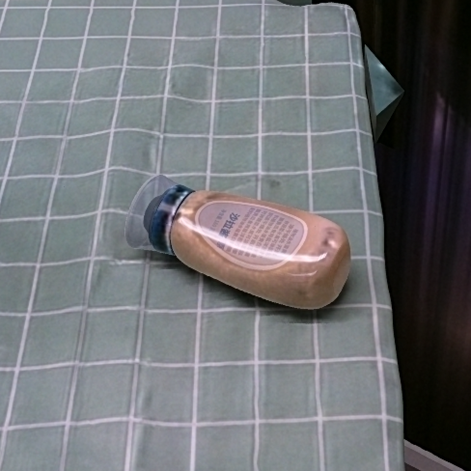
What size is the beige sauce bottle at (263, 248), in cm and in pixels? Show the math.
Real size ~ 15.7 cm
Opposite edges: (128, 210), (348, 273)
Apparent size = sqrt((348 - 128)**2 + (273 - 210)**2) = 229 px
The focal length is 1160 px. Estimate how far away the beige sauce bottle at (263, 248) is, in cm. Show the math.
Depth = focal length * real size / apparent size = 1160 * 15.7 / 229 = 79.5 cm
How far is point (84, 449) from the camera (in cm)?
69.0
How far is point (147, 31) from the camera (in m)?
1.019
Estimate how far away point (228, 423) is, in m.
0.711
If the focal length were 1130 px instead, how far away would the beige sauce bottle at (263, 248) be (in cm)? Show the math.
Depth = focal length * real size / apparent size = 1130 * 15.7 / 229 = 77.5 cm
